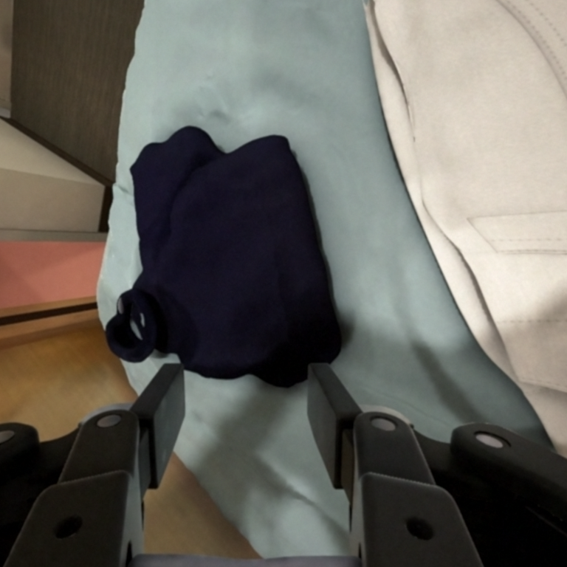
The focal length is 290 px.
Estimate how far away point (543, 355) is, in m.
0.141
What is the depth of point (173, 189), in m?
0.256
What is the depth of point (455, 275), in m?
0.174
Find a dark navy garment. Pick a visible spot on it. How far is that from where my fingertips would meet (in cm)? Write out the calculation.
Where the fingertips would meet: at (246, 386), depth ≈ 11.2 cm
Dark navy garment: at (231, 277), depth ≈ 23.3 cm
Forward = object depth - fingertip depth = 23.3 - 11.2 = 12.1 cm
Right of the fingertips ≈ -1.3 cm
Down from the fingertips ≈ -5.4 cm
Distance = √(forward² + right² + down²) = √(12.1² + (-1.3)² + (-5.4)²) = 13.3 cm
